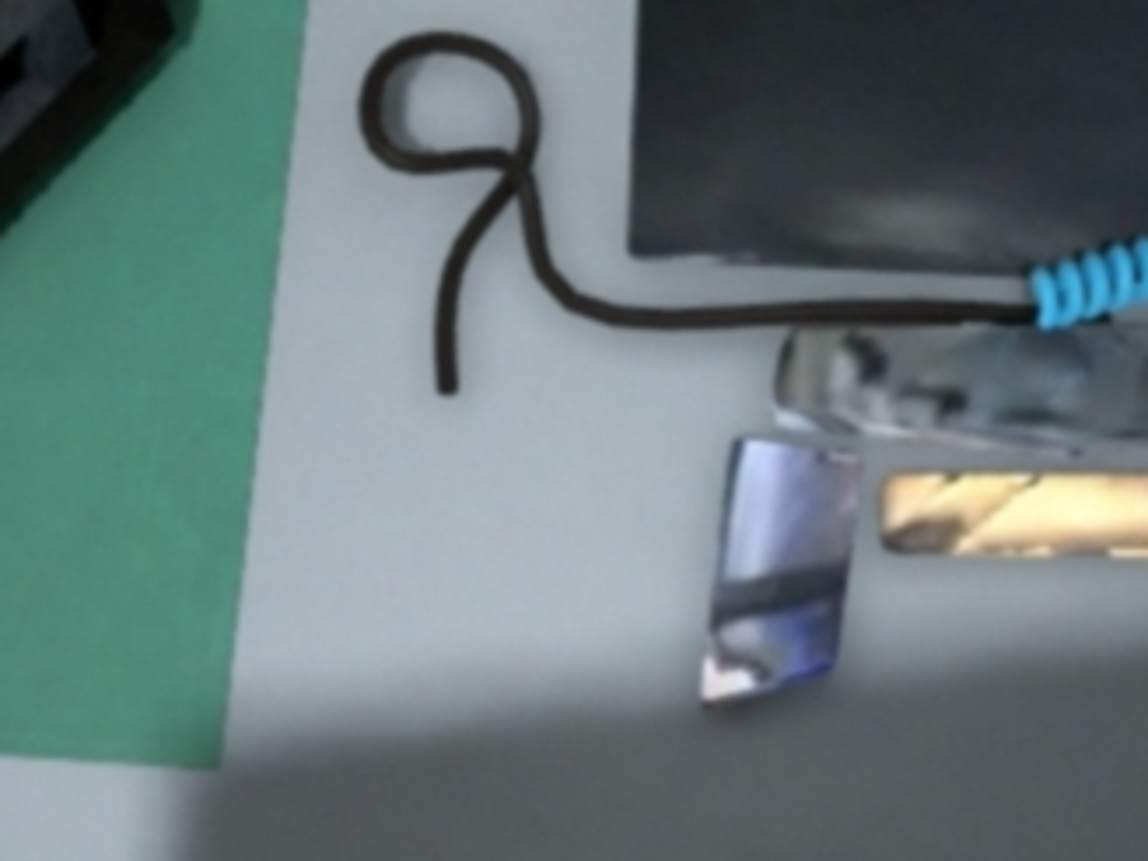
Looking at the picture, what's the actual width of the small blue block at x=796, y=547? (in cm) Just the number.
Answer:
2.7
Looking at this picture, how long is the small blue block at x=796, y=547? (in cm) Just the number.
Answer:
5.3
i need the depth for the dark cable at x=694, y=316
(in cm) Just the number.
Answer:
43.0
